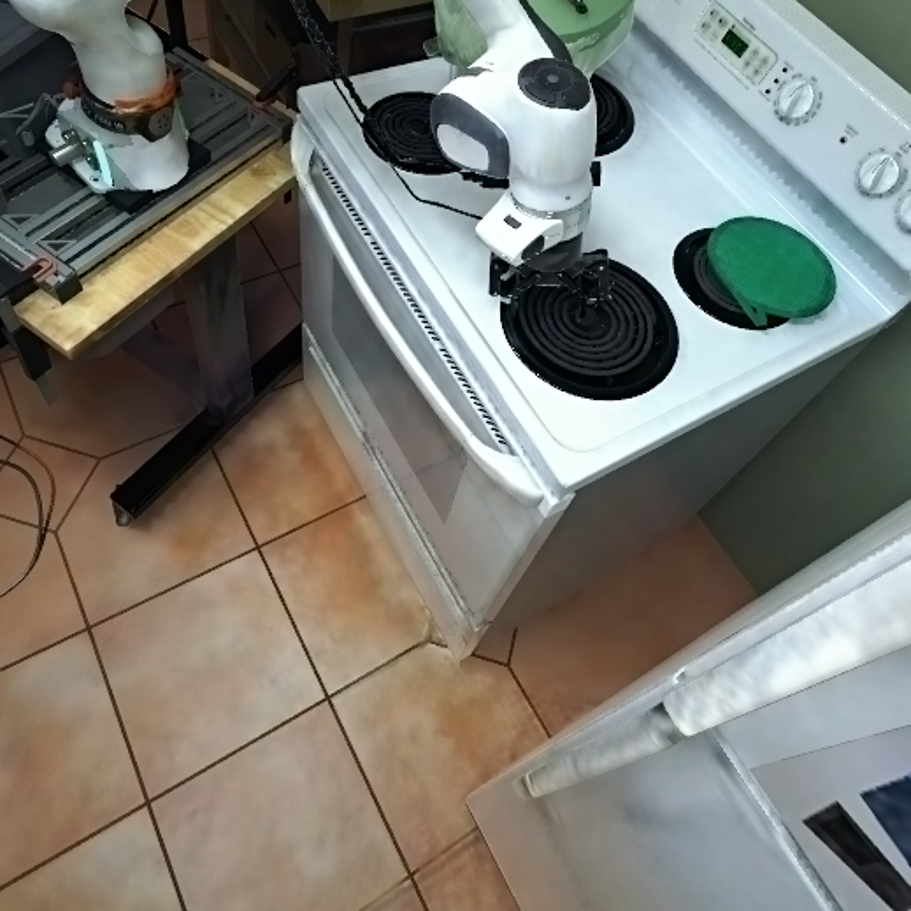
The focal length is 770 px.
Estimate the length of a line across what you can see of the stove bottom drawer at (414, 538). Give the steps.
Actual size: about 76.2 cm
Edge pixels: (302, 342), (475, 645)
Size in pixels = sqrt((475 - 302)^2 + (645 - 342)^2) = 349 px
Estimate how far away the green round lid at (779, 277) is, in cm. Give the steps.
Actual size: about 19.1 cm
Edge pixels: (732, 219), (811, 315)
Size in pixels = sqrt((811 - 732)^2 + (315 - 219)^2) = 124 px
Depth = focal length * actual size / size in pixels = 770 * 19.1 / 124 = 118.6 cm
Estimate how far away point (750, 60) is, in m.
1.133
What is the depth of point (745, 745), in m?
0.535
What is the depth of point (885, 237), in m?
1.027
